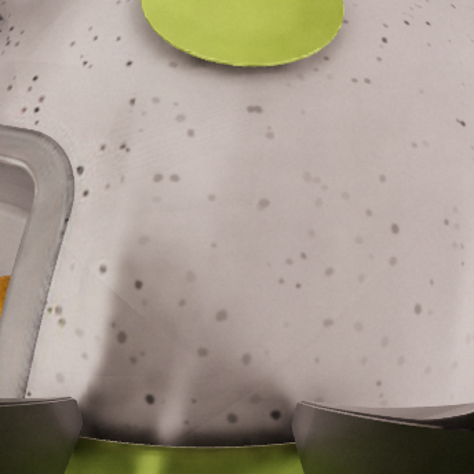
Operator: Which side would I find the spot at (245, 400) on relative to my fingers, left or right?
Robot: Right
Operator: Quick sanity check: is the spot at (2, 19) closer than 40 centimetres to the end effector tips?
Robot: Yep
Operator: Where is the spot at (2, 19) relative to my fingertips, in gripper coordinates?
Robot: Left: 9.5 centimetres, up: 13.6 centimetres and forward: 8.8 centimetres
